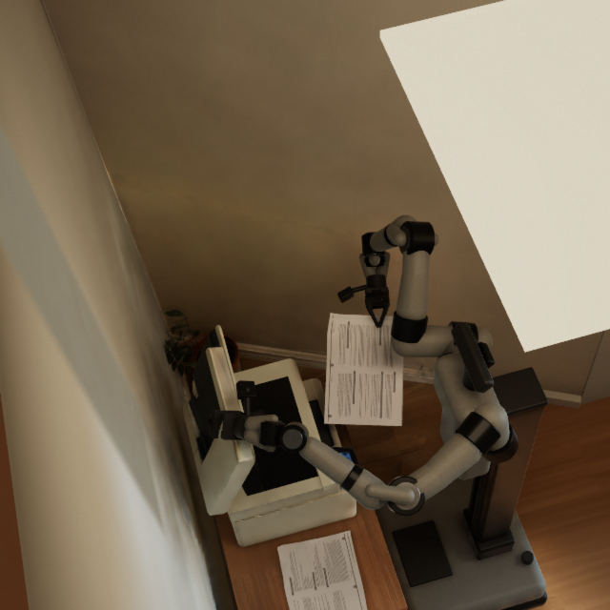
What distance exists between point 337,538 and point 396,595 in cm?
22.9

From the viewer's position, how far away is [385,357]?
284.1cm

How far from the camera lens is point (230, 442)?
2.52m

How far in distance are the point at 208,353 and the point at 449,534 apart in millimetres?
1294

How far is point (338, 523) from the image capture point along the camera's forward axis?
296.9 centimetres

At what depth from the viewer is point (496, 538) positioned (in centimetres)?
338.0

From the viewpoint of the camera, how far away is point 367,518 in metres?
2.97

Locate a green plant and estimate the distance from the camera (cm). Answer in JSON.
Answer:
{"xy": [176, 348], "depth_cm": 366.9}

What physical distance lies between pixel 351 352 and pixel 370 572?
24.43 inches

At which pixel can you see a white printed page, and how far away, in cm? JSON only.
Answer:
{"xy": [363, 355], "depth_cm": 284.9}

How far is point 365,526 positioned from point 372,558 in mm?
94

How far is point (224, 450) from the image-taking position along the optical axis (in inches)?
100.94

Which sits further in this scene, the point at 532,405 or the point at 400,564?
the point at 400,564

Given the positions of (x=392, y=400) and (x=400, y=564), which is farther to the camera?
(x=400, y=564)

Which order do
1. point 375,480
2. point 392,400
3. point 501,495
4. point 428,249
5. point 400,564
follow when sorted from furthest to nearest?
point 400,564 → point 501,495 → point 392,400 → point 428,249 → point 375,480

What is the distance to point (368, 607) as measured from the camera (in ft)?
9.29

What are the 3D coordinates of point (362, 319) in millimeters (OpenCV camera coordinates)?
(161, 41, 2876)

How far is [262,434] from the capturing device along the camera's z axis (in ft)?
7.80

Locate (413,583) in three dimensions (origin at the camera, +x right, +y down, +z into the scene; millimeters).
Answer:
(357, 920, 3402)
